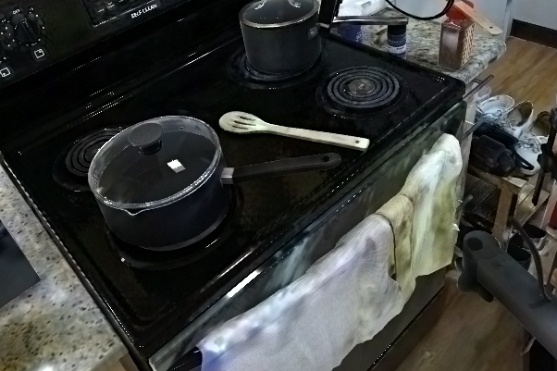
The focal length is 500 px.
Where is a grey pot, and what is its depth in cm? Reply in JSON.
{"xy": [295, 51], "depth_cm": 105.7}
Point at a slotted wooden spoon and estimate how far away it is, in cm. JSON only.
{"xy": [343, 140], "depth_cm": 89.8}
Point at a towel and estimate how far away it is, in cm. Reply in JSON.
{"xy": [431, 218], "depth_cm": 103.7}
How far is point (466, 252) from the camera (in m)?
0.354
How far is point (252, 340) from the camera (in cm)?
71.1
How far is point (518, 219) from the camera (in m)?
1.543
